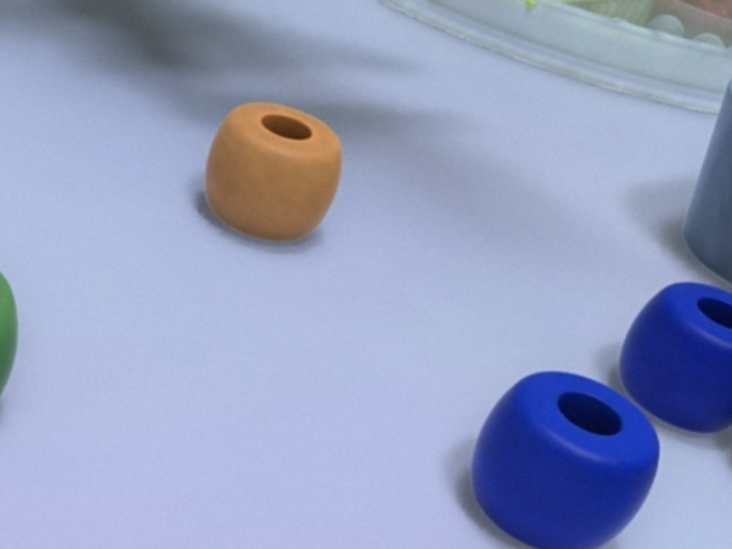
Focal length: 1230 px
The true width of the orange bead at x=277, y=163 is 1 in.
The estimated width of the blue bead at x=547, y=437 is 1 in.
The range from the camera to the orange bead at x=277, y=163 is 10 in.
